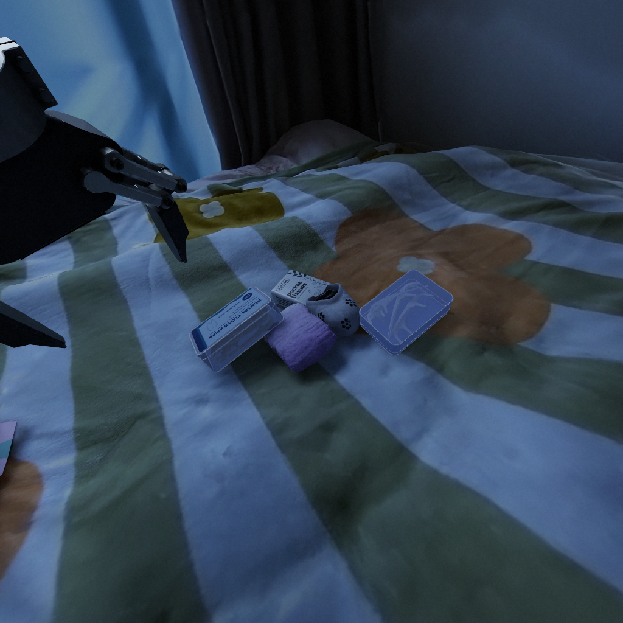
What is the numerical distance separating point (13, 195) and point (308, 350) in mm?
200

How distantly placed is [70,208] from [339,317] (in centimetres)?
20.4

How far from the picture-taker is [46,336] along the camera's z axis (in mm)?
171

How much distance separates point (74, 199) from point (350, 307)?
0.694 feet

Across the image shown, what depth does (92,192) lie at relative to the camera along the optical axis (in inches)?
5.28

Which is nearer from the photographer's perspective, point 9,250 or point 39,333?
point 9,250

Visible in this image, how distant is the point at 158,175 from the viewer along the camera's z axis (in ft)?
0.506

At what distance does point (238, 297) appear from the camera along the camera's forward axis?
304 millimetres

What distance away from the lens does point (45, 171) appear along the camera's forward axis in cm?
12.1

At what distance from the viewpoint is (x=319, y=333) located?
0.255 m

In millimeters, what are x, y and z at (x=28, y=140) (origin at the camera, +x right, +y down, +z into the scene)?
(-105, -63, 101)

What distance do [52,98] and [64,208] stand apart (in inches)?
1.79

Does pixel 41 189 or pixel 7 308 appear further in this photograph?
pixel 7 308

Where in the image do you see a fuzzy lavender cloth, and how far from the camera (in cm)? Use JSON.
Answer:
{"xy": [299, 333], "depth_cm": 25.9}

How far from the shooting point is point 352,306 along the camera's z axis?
27.2 cm

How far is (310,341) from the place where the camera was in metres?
0.252

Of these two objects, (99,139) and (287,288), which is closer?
(99,139)

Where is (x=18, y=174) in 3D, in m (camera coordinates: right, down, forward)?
(-0.123, -0.057, 0.114)
